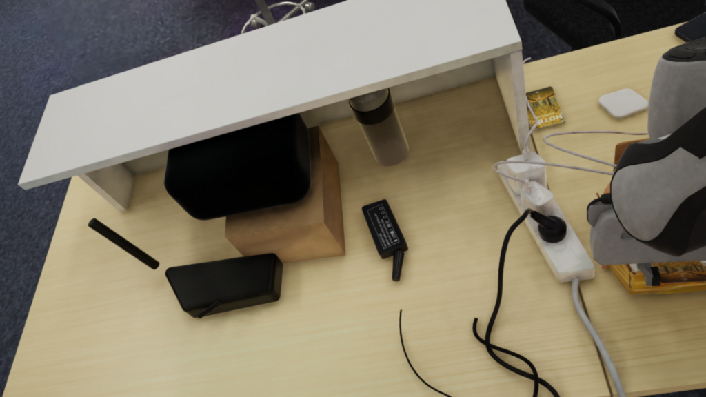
(1) Estimate the distance that separates the bottle @ (x=382, y=136) and the black rectangular box @ (x=240, y=286).
Solution: 13.2 inches
(2) Estimate the distance that separates the black cable @ (x=489, y=327) and the grey cable @ (x=582, y=315).
Solution: 4.8 inches
(3) Estimate the distance that separates pixel (x=445, y=27) and the white shelf @ (x=287, y=63).
Solution: 9.6 inches
(4) Estimate the distance that separates the white charger @ (x=541, y=202) and pixel (x=160, y=107).
Solution: 23.8 inches
